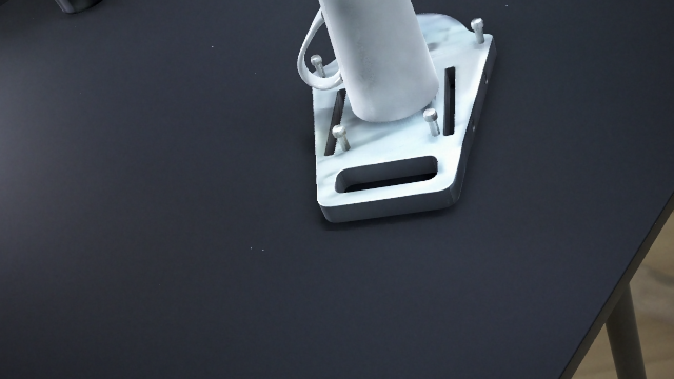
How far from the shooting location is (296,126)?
67.8 centimetres

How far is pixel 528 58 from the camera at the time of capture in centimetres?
63.2

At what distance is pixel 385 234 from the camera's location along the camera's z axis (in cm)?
52.9

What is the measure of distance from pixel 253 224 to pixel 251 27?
0.378 meters

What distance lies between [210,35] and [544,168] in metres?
0.541

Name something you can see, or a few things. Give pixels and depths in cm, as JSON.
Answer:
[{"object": "white slab", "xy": [413, 138], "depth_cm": 57.0}, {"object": "mug", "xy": [387, 83], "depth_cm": 56.8}]

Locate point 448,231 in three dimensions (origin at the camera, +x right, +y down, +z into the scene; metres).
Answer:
(0.085, 0.032, 0.510)

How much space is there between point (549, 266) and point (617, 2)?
33.1 centimetres

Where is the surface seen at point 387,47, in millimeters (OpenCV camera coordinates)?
(41, -117, 548)

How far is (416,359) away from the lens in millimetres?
439

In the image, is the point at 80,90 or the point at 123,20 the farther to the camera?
the point at 123,20

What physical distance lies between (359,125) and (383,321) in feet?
0.676

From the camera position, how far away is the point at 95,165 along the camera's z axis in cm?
75.3

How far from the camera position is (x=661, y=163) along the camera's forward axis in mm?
489

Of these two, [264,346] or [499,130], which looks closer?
[264,346]

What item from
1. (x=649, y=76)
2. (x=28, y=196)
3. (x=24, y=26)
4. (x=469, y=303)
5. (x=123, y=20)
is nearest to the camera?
(x=469, y=303)

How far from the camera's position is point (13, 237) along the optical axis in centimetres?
70.3

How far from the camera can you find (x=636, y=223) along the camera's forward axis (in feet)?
1.504
